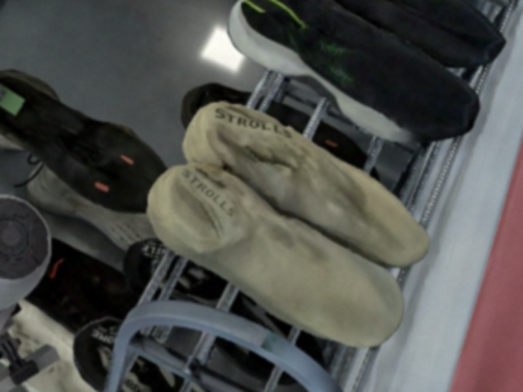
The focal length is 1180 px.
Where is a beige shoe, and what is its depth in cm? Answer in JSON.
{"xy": [354, 293], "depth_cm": 106.3}
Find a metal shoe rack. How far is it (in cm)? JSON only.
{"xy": [311, 374], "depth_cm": 93.2}
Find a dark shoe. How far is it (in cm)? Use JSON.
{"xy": [97, 147], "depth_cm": 147.7}
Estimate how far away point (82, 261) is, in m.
1.61
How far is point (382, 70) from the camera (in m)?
1.20
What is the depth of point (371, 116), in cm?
118.3
